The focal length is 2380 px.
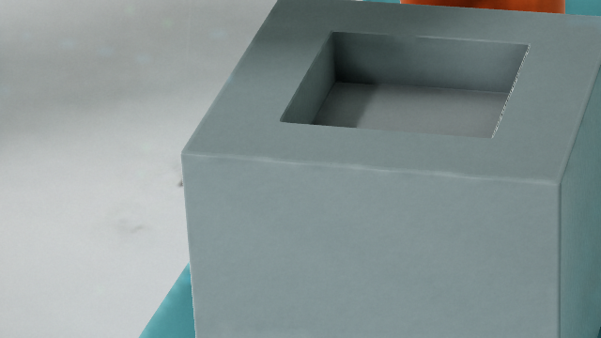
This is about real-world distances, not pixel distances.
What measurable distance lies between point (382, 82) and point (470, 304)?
3.24 inches

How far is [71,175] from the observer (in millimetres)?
943

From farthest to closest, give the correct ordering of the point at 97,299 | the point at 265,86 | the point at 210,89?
the point at 210,89
the point at 97,299
the point at 265,86

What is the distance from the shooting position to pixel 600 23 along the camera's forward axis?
1.996 feet

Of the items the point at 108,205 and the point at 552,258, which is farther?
the point at 108,205

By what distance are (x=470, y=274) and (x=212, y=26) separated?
1.699 ft

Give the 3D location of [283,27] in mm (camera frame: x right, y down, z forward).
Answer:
(-4, -37, 615)

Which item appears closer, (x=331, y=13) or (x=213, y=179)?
(x=213, y=179)

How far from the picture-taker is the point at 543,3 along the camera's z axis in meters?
0.646

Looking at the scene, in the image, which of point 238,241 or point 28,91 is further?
point 28,91

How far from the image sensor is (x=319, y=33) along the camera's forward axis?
0.611m

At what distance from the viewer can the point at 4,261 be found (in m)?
0.886

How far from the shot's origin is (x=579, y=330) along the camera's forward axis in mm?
589

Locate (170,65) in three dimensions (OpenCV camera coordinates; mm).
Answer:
(-56, -45, 1025)

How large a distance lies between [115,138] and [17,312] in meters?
0.133

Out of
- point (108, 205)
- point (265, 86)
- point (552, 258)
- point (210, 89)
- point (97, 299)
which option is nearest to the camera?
point (552, 258)

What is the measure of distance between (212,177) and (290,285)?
0.033m

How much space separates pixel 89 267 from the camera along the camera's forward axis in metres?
0.880

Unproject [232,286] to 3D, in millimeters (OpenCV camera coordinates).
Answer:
(-16, 28, 572)

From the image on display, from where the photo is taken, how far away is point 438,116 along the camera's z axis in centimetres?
59.9

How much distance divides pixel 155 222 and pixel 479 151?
1.213ft

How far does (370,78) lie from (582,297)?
80 millimetres

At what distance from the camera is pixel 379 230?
554mm
